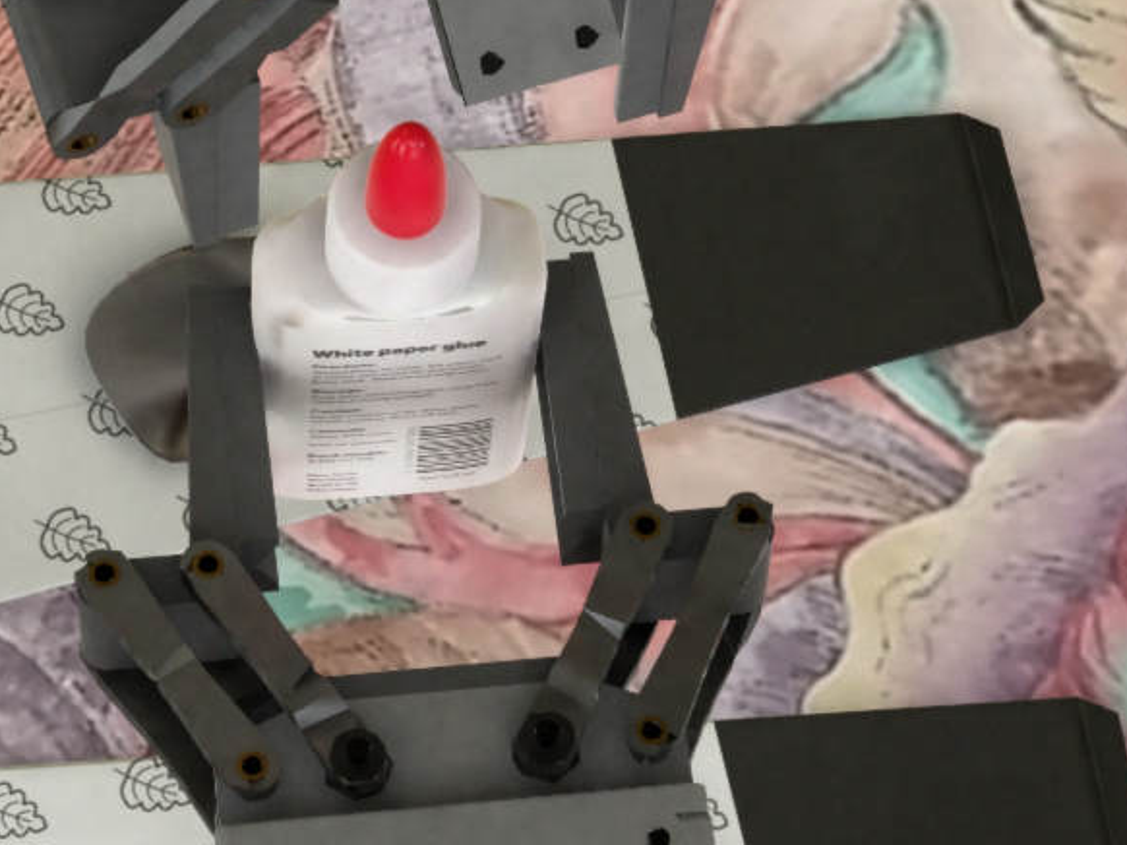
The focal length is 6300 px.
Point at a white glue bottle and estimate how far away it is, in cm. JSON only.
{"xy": [368, 336], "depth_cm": 118.1}
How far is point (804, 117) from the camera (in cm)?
144.8
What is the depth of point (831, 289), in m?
1.427
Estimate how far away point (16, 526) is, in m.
1.399
